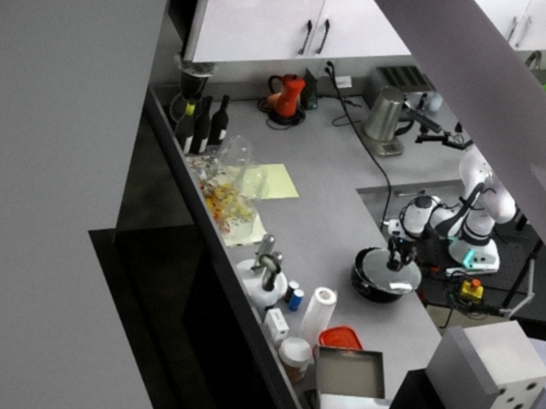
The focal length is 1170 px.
Prompt: How far off is the grey tray at (366, 366) from whoever took this picture?
Response: 4.20m

Prompt: Now determine: the spot at (205, 204) or the spot at (178, 285), which is farther from the camera?
Response: the spot at (178, 285)

Prompt: I want to know how far the silver electric kettle at (384, 116) is from the camera.
Response: 5.37m

Prompt: Need depth of the red moka pot at (293, 82) from the camera.
Response: 5.28m

Prompt: Depth reading at the spot at (362, 259)?
Response: 4.83m

Prompt: Distance of the spot at (279, 312) from the lens?
Response: 4.32m

Prompt: Which sits further from the lens, the spot at (274, 218) or the spot at (431, 370)?
Response: the spot at (274, 218)

